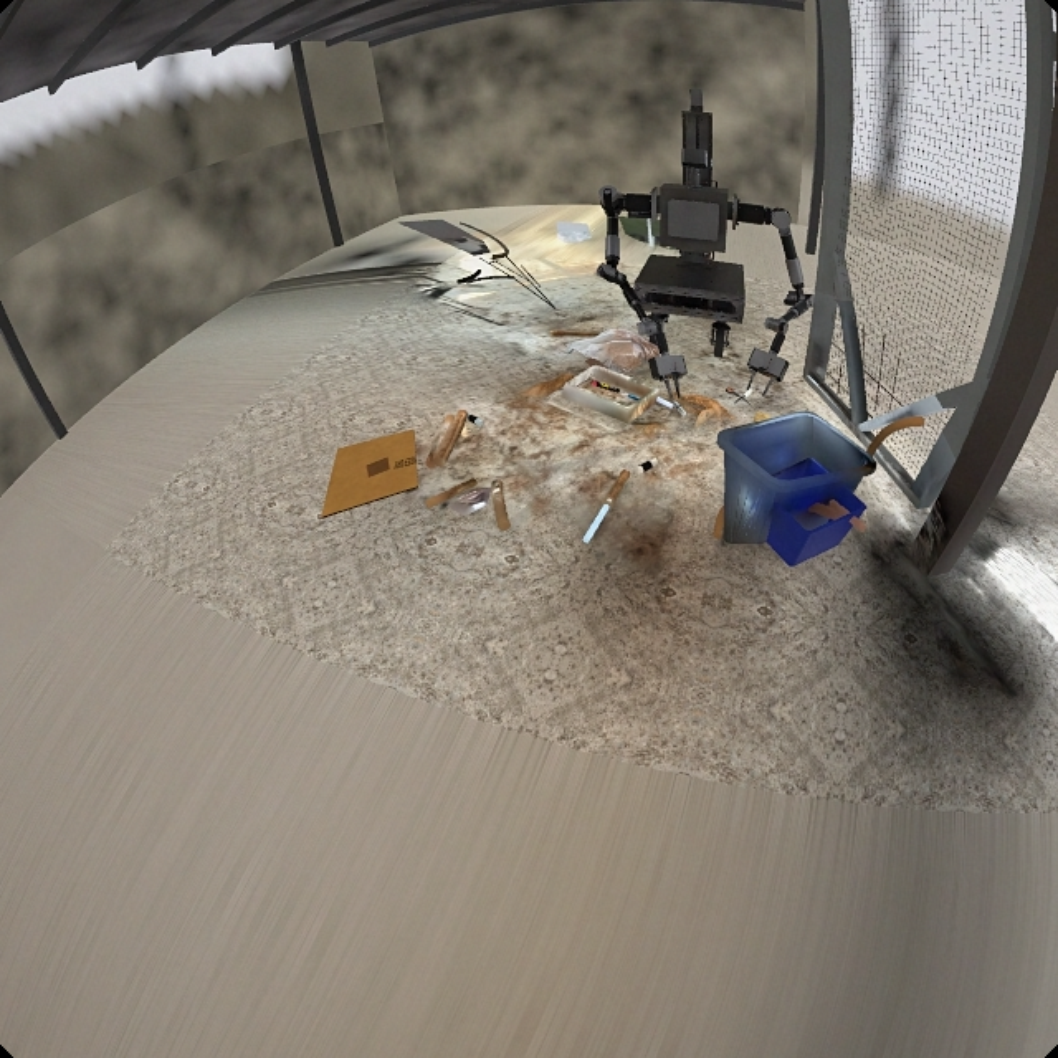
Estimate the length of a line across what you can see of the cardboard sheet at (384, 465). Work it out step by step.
Real span: about 35.4 cm
Edge pixels: (329, 483), (416, 456)
Span in the image = sqrt((416 - 329)^2 + (483 - 456)^2) = 91 px
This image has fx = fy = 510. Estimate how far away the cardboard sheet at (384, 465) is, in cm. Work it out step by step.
Depth = focal length * real span / span in the image = 510 * 35.4 / 91 = 198.4 cm
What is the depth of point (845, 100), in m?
1.028
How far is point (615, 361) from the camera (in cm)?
211.7
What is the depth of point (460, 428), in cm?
195.4
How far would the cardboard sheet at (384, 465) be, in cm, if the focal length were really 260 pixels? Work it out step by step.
Depth = focal length * real span / span in the image = 260 * 35.4 / 91 = 101.1 cm
